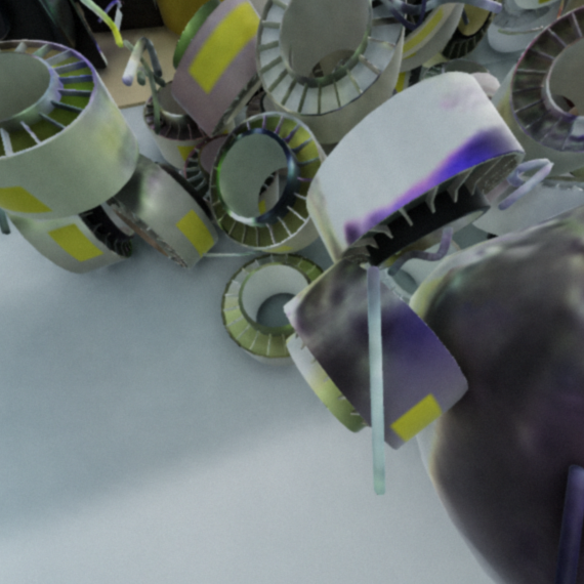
Tell me the distance between the camera and point (325, 209). (in inches) Answer in JSON.
Answer:
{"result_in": 3}
I'm trying to figure out if point (581, 7) or the motor stator at (444, 175) is closer to the camera. Which? Answer in JSON.
Answer:
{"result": "motor stator at (444, 175)"}
Depth of point (559, 547) from the viewer? (in inches) Answer in JSON.
Answer:
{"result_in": 2}
hey which is further back, point (103, 528) or point (373, 227)
Answer in JSON.
Answer:
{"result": "point (103, 528)"}
Work out whether point (364, 330) or point (570, 17) is the more distant one. Answer in JSON.
Answer:
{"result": "point (570, 17)"}
